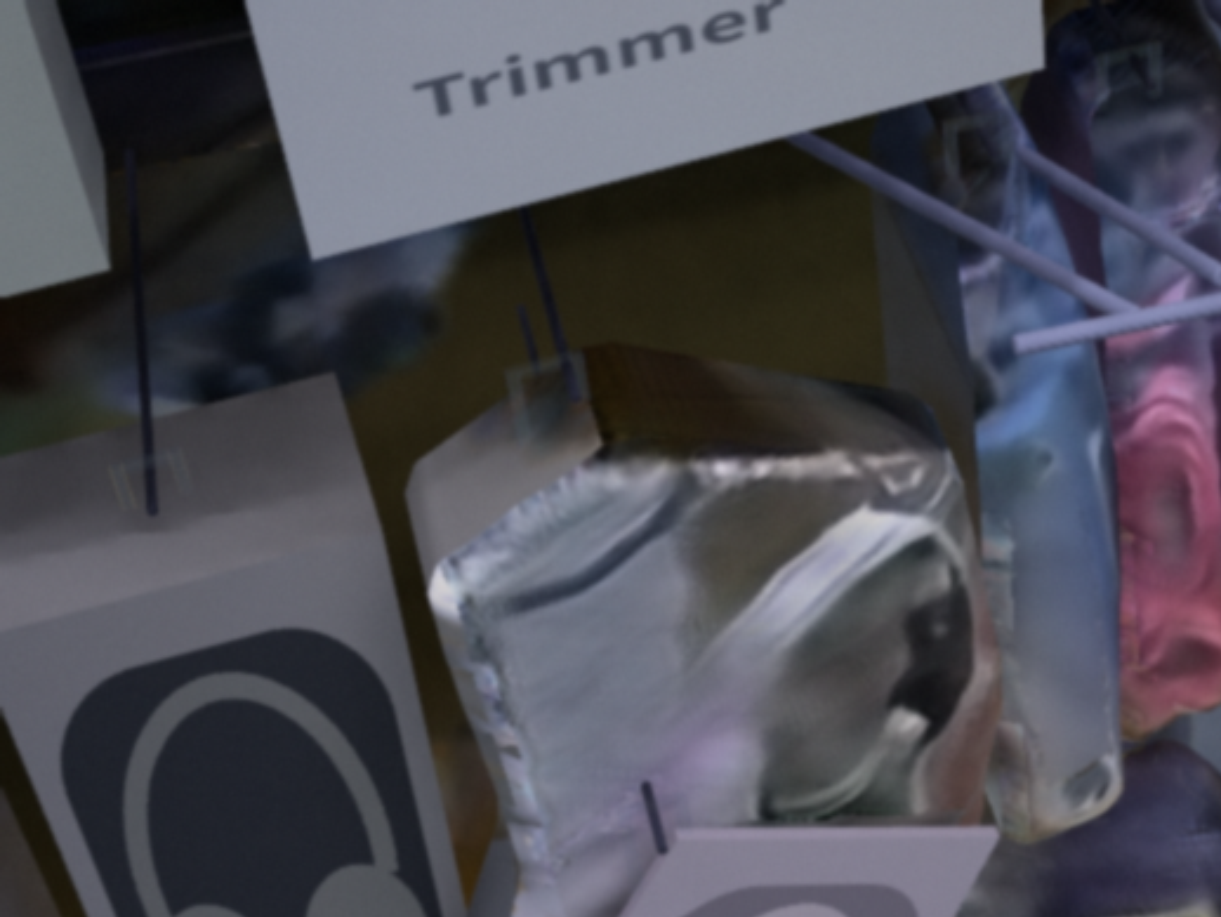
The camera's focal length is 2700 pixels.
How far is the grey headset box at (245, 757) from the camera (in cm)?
69.1
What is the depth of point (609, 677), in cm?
67.1
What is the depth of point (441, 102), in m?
0.544
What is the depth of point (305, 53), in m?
0.531
